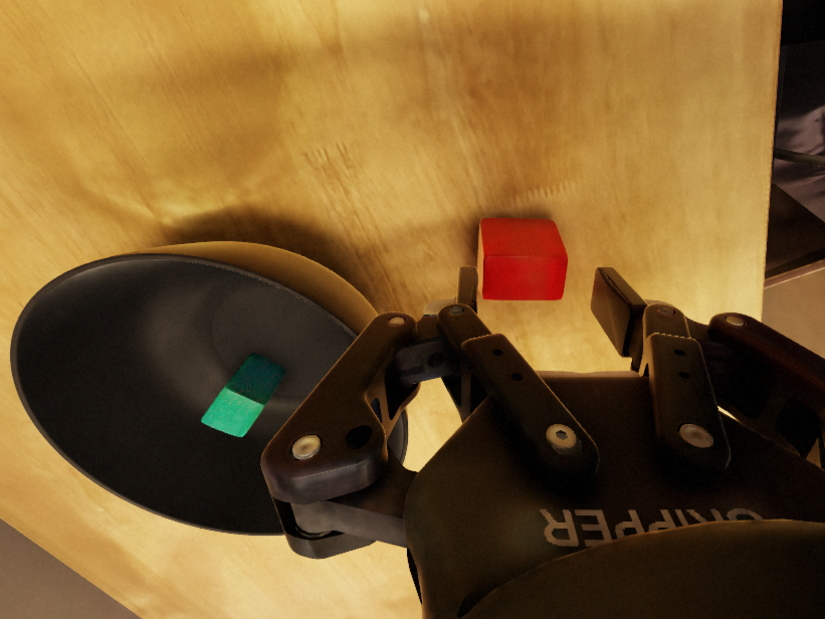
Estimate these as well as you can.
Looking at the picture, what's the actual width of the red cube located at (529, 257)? 4.6 cm.
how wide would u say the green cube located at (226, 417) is 2.3 cm.
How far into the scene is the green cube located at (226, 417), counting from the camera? 20.7 cm.
